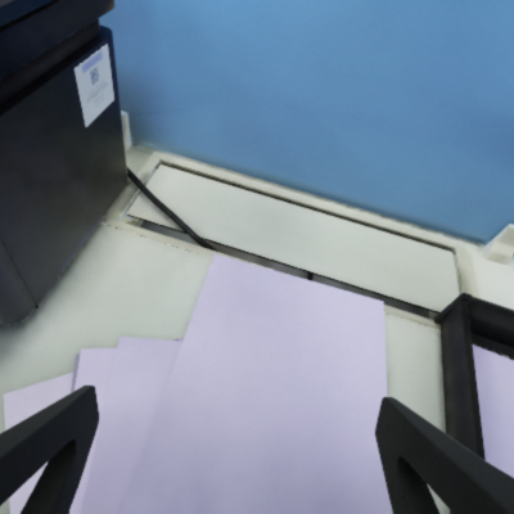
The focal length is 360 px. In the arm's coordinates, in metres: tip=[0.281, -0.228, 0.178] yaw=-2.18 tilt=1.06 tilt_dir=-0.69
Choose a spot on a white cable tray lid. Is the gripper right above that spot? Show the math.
White cable tray lid: pixel (271, 239)
Going straight down, the gripper lands at: (192, 492)
Offset right in the picture ≈ 0.069 m
Offset up in the picture ≈ 0.284 m
Picture right, in the arm's axes = (cos(yaw), sin(yaw)) = (cos(-2.18), sin(-2.18)) = (-0.572, -0.820)
Picture up, in the arm's axes = (-sin(yaw), cos(yaw)) = (0.820, -0.572)
Move = offset right · picture right + offset up · picture up = 0.069 · (-0.572, -0.820) + 0.284 · (0.820, -0.572) = (0.193, -0.219) m
New position = tip + move = (0.281, -0.228) + (0.193, -0.219) = (0.474, -0.447) m
Distance to move = √(0.193² + (-0.219)²) = 0.292 m
Lined up (within 0.02 m)? 0.292 ≥ 0.02, so no
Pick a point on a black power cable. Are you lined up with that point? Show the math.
Black power cable: pixel (165, 210)
Going straight down, the gripper lands at: (192, 492)
Offset right in the picture ≈ -0.073 m
Offset up in the picture ≈ 0.298 m
Picture right, in the arm's axes = (cos(yaw), sin(yaw)) = (cos(-2.18), sin(-2.18)) = (-0.572, -0.820)
Picture up, in the arm's axes = (-sin(yaw), cos(yaw)) = (0.820, -0.572)
Move = offset right · picture right + offset up · picture up = -0.073 · (-0.572, -0.820) + 0.298 · (0.820, -0.572) = (0.286, -0.111) m
New position = tip + move = (0.281, -0.228) + (0.286, -0.111) = (0.567, -0.339) m
Distance to move = √(0.286² + (-0.111)²) = 0.307 m
Lined up (within 0.02 m)? 0.307 ≥ 0.02, so no
